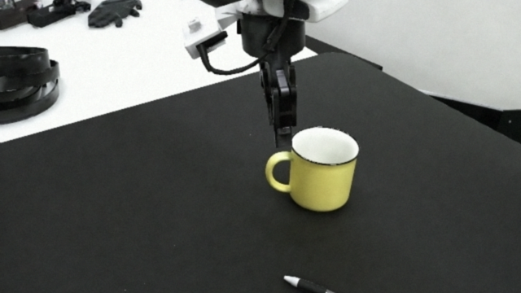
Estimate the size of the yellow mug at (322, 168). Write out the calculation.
Physical size ≈ 11.2 cm
Endpoints: (272, 155), (352, 176)
Size in the image = sqrt((352 - 272)^2 + (176 - 155)^2) = 83 px
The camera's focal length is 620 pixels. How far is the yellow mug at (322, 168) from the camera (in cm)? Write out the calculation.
Depth = focal length * physical size / size in the image = 620 * 11.2 / 83 = 83.7 cm
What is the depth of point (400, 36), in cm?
203.9
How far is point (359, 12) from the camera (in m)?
2.107
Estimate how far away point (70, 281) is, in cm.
69.7
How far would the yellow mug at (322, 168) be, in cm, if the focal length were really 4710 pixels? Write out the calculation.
Depth = focal length * physical size / size in the image = 4710 * 11.2 / 83 = 635.6 cm
